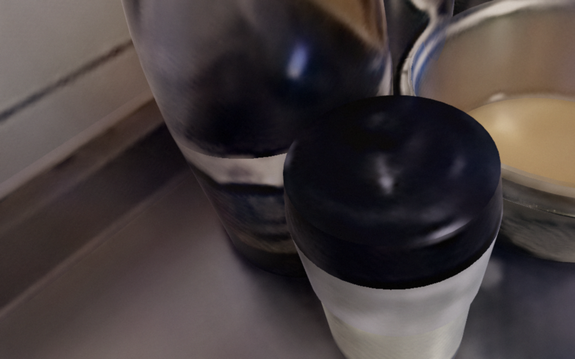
So how far away from us is pixel (445, 345) in this picture? Measure in inches. Reply in plain English. The depth of pixel (445, 345) is 6.0 inches.
If you stretched a string from pixel (445, 345) straight to pixel (516, 1), how long would it be? Measure in inches. Reply in plain English. The distance separating pixel (445, 345) and pixel (516, 1) is roughly 7.6 inches.
am i right that pixel (564, 247) is further from camera than pixel (466, 33) No.
Between pixel (516, 1) and pixel (468, 238), what's closest to the camera? Reply in plain English. Of pixel (516, 1) and pixel (468, 238), nearest the camera position is pixel (468, 238).
Quick one: depth of pixel (464, 276)? Measure in inches. Reply in plain English. The depth of pixel (464, 276) is 4.4 inches.
What's the length of the vector from pixel (322, 251) to pixel (464, 276)? Measure in inches. Reply in plain English. From pixel (322, 251) to pixel (464, 276) it is 1.5 inches.
